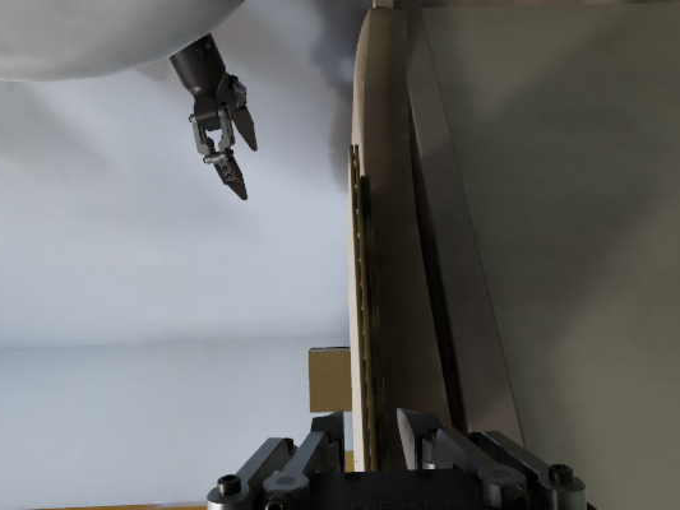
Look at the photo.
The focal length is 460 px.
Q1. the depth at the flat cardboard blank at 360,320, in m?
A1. Roughly 0.264 meters

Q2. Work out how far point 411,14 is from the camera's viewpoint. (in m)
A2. Roughly 0.584 meters

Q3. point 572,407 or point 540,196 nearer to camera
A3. Point 572,407

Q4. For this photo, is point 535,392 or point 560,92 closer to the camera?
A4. Point 535,392

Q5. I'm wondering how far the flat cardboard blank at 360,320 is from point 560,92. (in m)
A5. Roughly 0.401 meters

